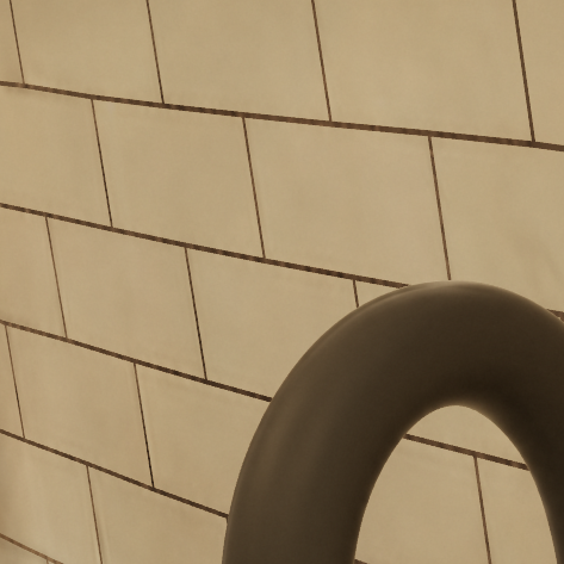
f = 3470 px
Question: What distance is the spot at [225, 490] from the camera at? (in m)
Answer: 0.932

Question: What distance is the spot at [296, 371] from the camera at? (in m)
Answer: 0.625

Question: What distance is the spot at [70, 315] from the camera at? (in m)
Answer: 1.010

